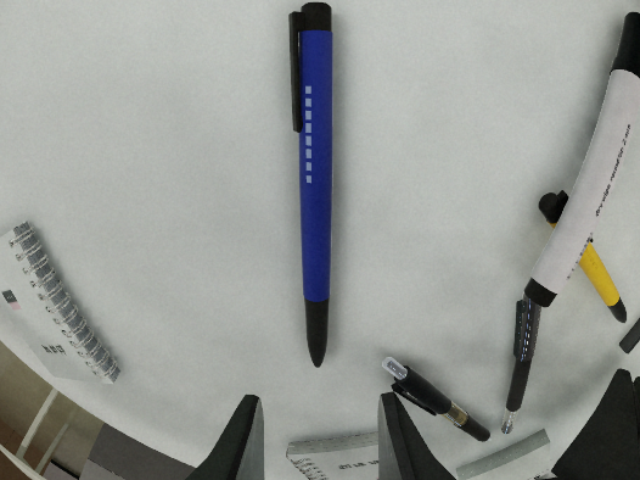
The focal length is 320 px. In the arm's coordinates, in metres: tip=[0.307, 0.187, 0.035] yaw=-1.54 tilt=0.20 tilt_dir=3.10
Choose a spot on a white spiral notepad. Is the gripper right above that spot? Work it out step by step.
White spiral notepad: pixel (76, 346)
Spot straight below the gripper: (324, 343)
Offset right in the picture ≈ -0.141 m
Offset up in the picture ≈ -0.024 m
Picture right, in the arm's axes = (cos(yaw), sin(yaw)) = (cos(-1.54), sin(-1.54)) = (0.031, -1.000)
Picture up, in the arm's axes = (-sin(yaw), cos(yaw)) = (1.000, 0.031)
Move = offset right * picture right + offset up * picture up = -0.141 * (0.031, -1.000) + (-0.024) * (1.000, 0.031) = (-0.028, 0.140) m
Goal = tip + move = (0.307, 0.187) + (-0.028, 0.140) = (0.279, 0.327) m
Length of the move = sqrt((-0.028)^2 + 0.140^2) = 0.143 m
Lined up (within 0.02 m)? 0.143 >= 0.02, so no
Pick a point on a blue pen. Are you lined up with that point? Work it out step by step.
Blue pen: pixel (314, 43)
Spot straight below the gripper: (324, 343)
Offset right in the picture ≈ -0.003 m
Offset up in the picture ≈ 0.111 m
Picture right, in the arm's axes = (cos(yaw), sin(yaw)) = (cos(-1.54), sin(-1.54)) = (0.031, -1.000)
Picture up, in the arm's axes = (-sin(yaw), cos(yaw)) = (1.000, 0.031)
Move = offset right * picture right + offset up * picture up = -0.003 * (0.031, -1.000) + 0.111 * (1.000, 0.031) = (0.111, 0.006) m
Goal = tip + move = (0.307, 0.187) + (0.111, 0.006) = (0.418, 0.193) m
Length of the move = sqrt(0.111^2 + 0.006^2) = 0.111 m
Lined up (within 0.02 m)? 0.111 >= 0.02, so no
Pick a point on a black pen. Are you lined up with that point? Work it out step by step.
Black pen: pixel (428, 400)
Spot straight below the gripper: (324, 343)
Offset right in the picture ≈ 0.054 m
Offset up in the picture ≈ -0.044 m
Picture right, in the arm's axes = (cos(yaw), sin(yaw)) = (cos(-1.54), sin(-1.54)) = (0.031, -1.000)
Picture up, in the arm's axes = (-sin(yaw), cos(yaw)) = (1.000, 0.031)
Move = offset right * picture right + offset up * picture up = 0.054 * (0.031, -1.000) + (-0.044) * (1.000, 0.031) = (-0.042, -0.055) m
Goal = tip + move = (0.307, 0.187) + (-0.042, -0.055) = (0.265, 0.132) m
Length of the move = sqrt((-0.042)^2 + (-0.055)^2) = 0.069 m
Lined up (within 0.02 m)? 0.069 >= 0.02, so no
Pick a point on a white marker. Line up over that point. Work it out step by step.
White marker: pixel (544, 278)
Spot straight below the gripper: (324, 343)
Offset right in the picture ≈ 0.079 m
Offset up in the picture ≈ 0.040 m
Picture right, in the arm's axes = (cos(yaw), sin(yaw)) = (cos(-1.54), sin(-1.54)) = (0.031, -1.000)
Picture up, in the arm's axes = (-sin(yaw), cos(yaw)) = (1.000, 0.031)
Move = offset right * picture right + offset up * picture up = 0.079 * (0.031, -1.000) + 0.040 * (1.000, 0.031) = (0.042, -0.078) m
Goal = tip + move = (0.307, 0.187) + (0.042, -0.078) = (0.349, 0.109) m
Length of the move = sqrt(0.042^2 + (-0.078)^2) = 0.089 m
Already lined up (within 0.02 m)? 0.089 >= 0.02, so no
